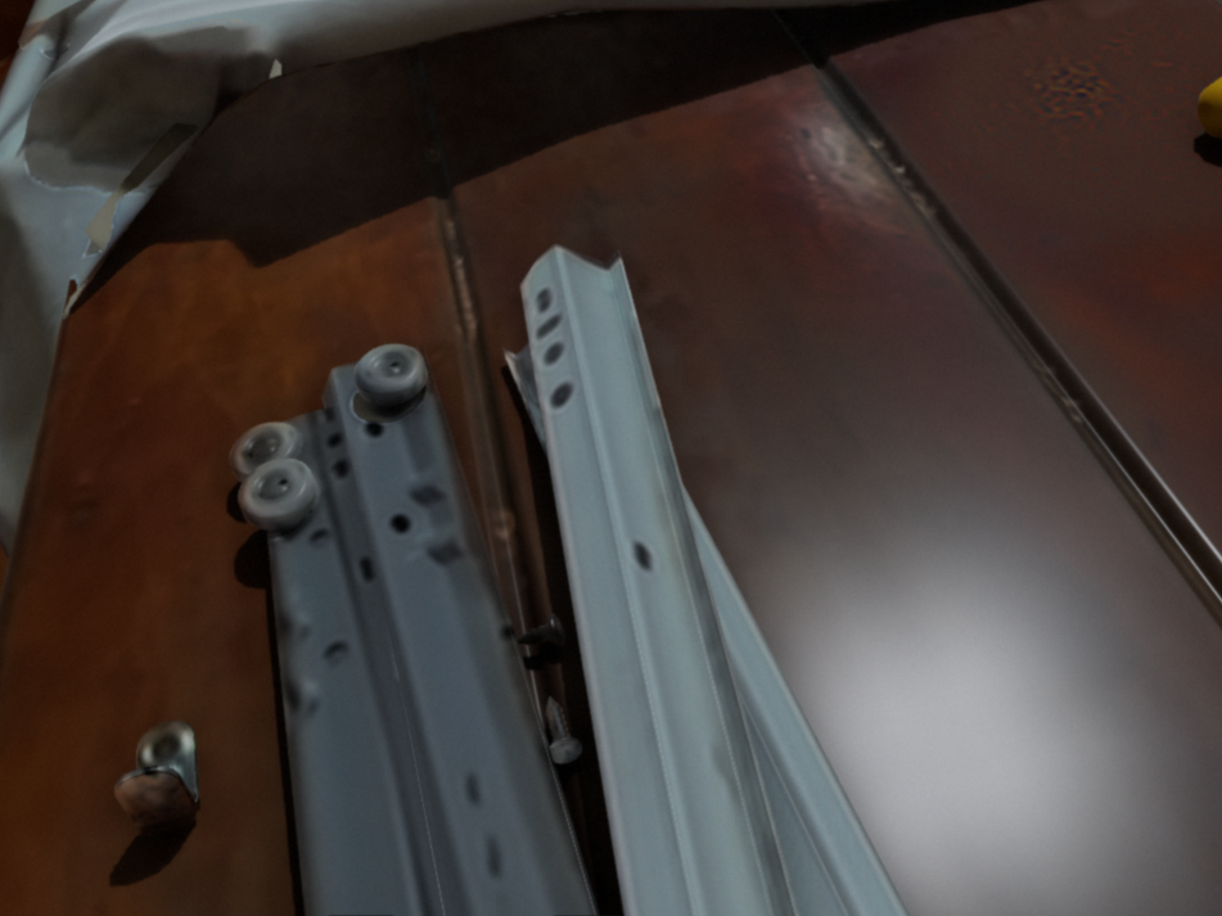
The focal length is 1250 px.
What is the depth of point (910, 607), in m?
0.25
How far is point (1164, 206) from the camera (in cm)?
33.2
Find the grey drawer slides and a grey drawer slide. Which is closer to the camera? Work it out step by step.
Grey drawer slides: at (512, 879), depth ≈ 21.1 cm
Grey drawer slide: at (348, 672), depth ≈ 24.8 cm
Comparison: 21.1 < 24.8
Closer: grey drawer slides
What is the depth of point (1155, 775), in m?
0.22
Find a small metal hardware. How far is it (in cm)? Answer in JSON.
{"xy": [168, 784], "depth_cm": 23.1}
